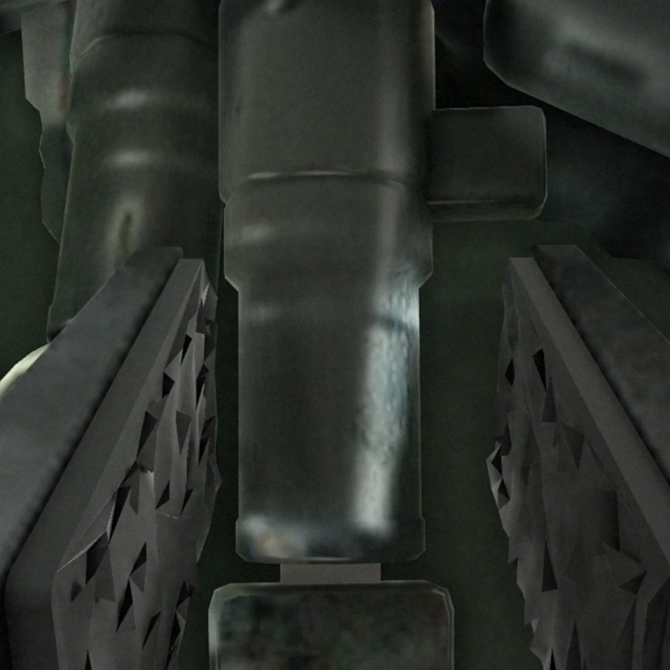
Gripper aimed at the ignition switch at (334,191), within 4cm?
yep
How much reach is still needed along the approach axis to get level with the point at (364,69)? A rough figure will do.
1cm
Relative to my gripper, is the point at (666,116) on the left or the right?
right
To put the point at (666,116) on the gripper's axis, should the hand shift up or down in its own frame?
up
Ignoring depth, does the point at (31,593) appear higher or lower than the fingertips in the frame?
lower
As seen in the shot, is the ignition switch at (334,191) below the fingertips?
nope
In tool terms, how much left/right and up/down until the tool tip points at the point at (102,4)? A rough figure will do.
left by 3cm; up by 3cm
